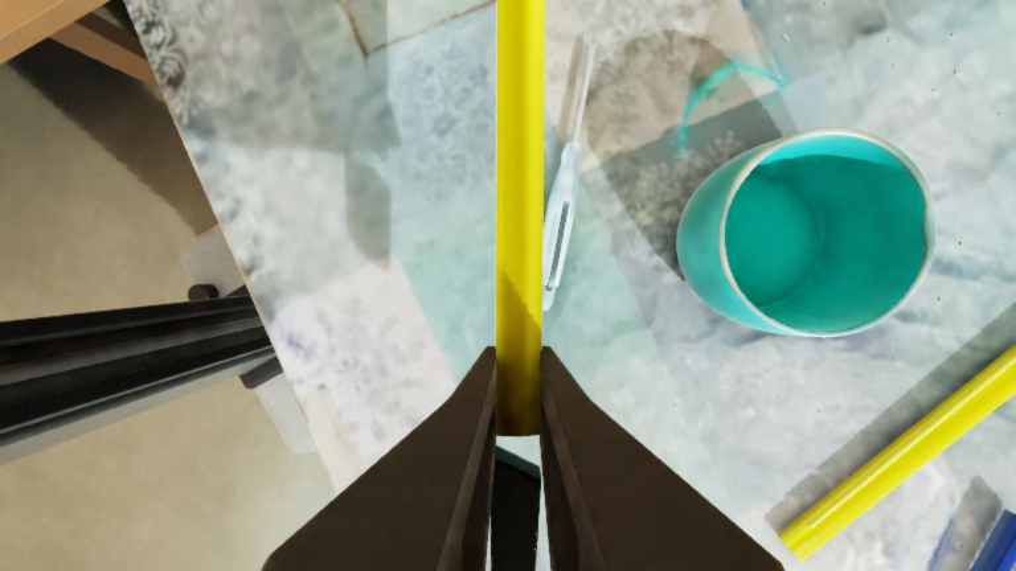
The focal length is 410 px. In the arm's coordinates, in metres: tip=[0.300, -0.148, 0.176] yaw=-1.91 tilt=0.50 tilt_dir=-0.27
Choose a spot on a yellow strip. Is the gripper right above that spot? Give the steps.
Yellow strip: pixel (992, 391)
Spot straight below the gripper: (523, 321)
Error right in the picture ≈ 0.208 m
Error up in the picture ≈ -0.028 m
Picture right, in the arm's axes = (cos(yaw), sin(yaw)) = (cos(-1.91), sin(-1.91)) = (-0.333, -0.943)
Picture up, in the arm's axes = (-sin(yaw), cos(yaw)) = (0.943, -0.333)
Move = error right × picture right + error up × picture up = 0.208 × (-0.333, -0.943) + (-0.028) × (0.943, -0.333) = (-0.096, -0.187) m
Goal = tip + move = (0.300, -0.148) + (-0.096, -0.187) = (0.204, -0.335) m
Length of the move = √((-0.096)² + (-0.187)²) = 0.210 m
Lined up (within 0.02 m)? 0.210 ≥ 0.02, so no
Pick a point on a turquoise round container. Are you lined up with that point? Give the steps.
Turquoise round container: pixel (849, 255)
Spot straight below the gripper: (523, 321)
Error right in the picture ≈ 0.141 m
Error up in the picture ≈ 0.032 m
Picture right, in the arm's axes = (cos(yaw), sin(yaw)) = (cos(-1.91), sin(-1.91)) = (-0.333, -0.943)
Picture up, in the arm's axes = (-sin(yaw), cos(yaw)) = (0.943, -0.333)
Move = error right × picture right + error up × picture up = 0.141 × (-0.333, -0.943) + 0.032 × (0.943, -0.333) = (-0.017, -0.144) m
Goal = tip + move = (0.300, -0.148) + (-0.017, -0.144) = (0.283, -0.292) m
Length of the move = √((-0.017)² + (-0.144)²) = 0.145 m
Lined up (within 0.02 m)? 0.145 ≥ 0.02, so no
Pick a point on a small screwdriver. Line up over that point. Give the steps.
Small screwdriver: pixel (564, 193)
Spot straight below the gripper: (523, 321)
Error right in the picture ≈ 0.018 m
Error up in the picture ≈ 0.059 m
Picture right, in the arm's axes = (cos(yaw), sin(yaw)) = (cos(-1.91), sin(-1.91)) = (-0.333, -0.943)
Picture up, in the arm's axes = (-sin(yaw), cos(yaw)) = (0.943, -0.333)
Move = error right × picture right + error up × picture up = 0.018 × (-0.333, -0.943) + 0.059 × (0.943, -0.333) = (0.050, -0.037) m
Goal = tip + move = (0.300, -0.148) + (0.050, -0.037) = (0.350, -0.185) m
Length of the move = √(0.050² + (-0.037)²) = 0.062 m
Lined up before the move (within 0.02 m)? 0.062 ≥ 0.02, so no
